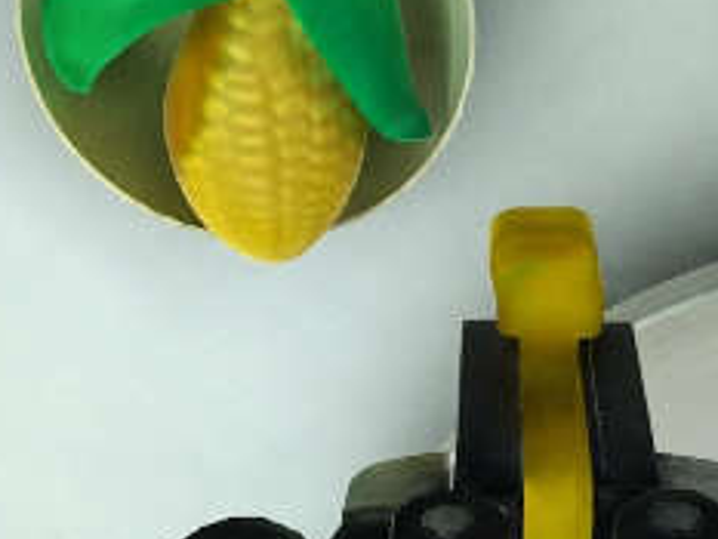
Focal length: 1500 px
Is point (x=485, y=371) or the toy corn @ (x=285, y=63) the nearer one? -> point (x=485, y=371)
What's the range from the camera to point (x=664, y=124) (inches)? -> roughly 12.3 in
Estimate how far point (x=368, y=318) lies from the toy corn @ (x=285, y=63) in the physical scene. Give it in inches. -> roughly 3.8 in
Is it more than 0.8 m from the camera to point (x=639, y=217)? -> no
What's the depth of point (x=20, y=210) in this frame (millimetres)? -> roughly 335 mm
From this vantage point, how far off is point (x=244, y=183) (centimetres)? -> roughly 26.3 cm
